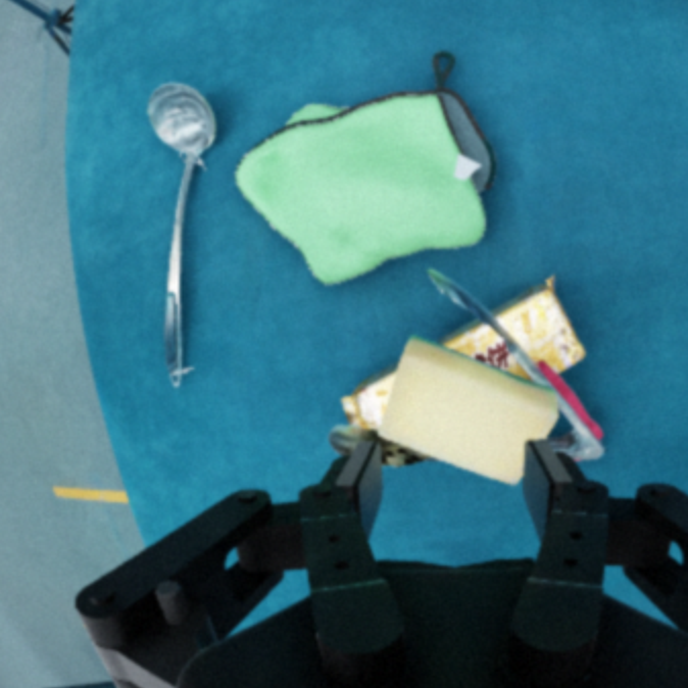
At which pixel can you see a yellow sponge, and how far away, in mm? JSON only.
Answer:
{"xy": [429, 417], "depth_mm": 275}

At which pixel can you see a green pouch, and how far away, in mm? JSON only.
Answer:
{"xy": [392, 143], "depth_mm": 309}

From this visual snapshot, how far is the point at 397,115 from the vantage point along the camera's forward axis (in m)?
0.311

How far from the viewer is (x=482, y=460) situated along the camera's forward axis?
0.916 feet

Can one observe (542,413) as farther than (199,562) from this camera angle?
Yes

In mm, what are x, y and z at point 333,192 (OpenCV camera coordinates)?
(-9, -101, 293)

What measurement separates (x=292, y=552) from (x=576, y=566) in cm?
7.0

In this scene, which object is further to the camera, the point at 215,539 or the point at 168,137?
the point at 168,137

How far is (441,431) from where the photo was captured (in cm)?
27.8

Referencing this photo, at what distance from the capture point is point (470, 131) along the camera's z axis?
0.978 feet

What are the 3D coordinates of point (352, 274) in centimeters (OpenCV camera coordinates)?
(0.6, -5.2, 34.1)

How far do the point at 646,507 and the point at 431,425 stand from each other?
196 mm

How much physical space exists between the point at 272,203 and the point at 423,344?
17.4cm

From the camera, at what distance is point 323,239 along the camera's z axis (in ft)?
1.047

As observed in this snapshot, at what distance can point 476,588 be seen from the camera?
6.9cm

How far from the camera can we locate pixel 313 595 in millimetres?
61

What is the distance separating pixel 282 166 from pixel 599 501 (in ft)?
1.071

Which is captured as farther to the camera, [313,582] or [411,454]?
[411,454]

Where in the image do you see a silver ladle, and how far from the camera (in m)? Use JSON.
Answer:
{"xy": [182, 119], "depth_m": 0.362}

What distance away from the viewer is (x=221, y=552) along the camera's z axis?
90 mm
